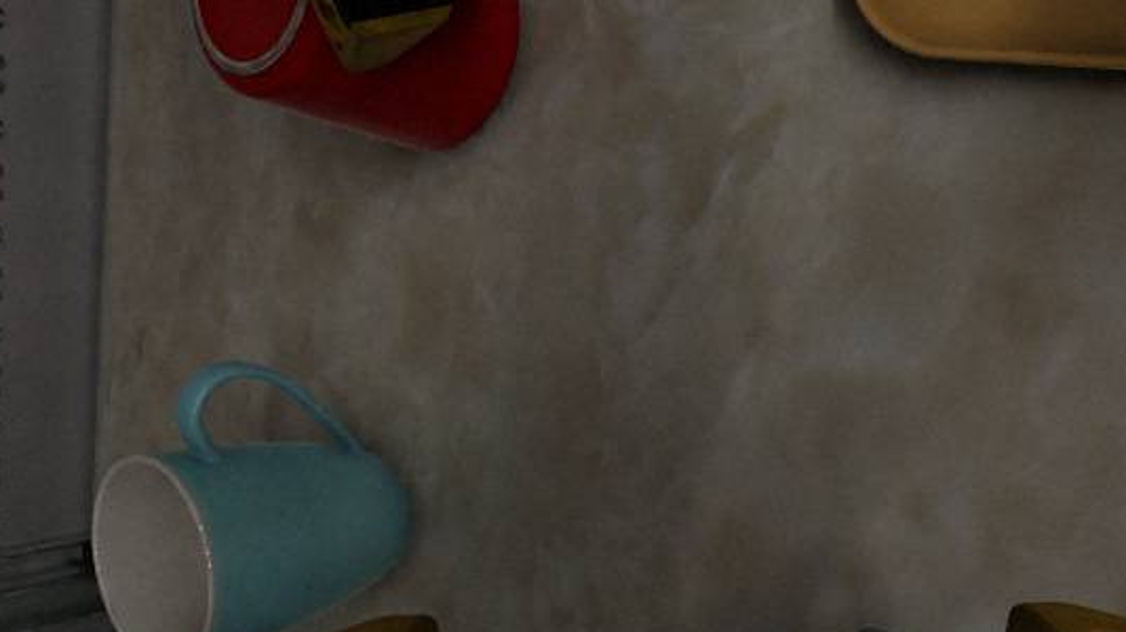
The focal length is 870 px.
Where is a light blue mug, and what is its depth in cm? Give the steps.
Position in the image: (220, 548)
Opposite edges: (144, 453), (320, 612)
Span in pixels = √((320 − 144)² + (612 − 453)²) = 237 px
True span ≈ 9.1 cm
Distance from the camera = focal length × true span ÷ span in pixels = 870 × 9.1 ÷ 237 = 33.4 cm
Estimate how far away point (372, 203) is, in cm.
39.2
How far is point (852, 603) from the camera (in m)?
0.289
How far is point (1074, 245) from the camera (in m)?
0.243
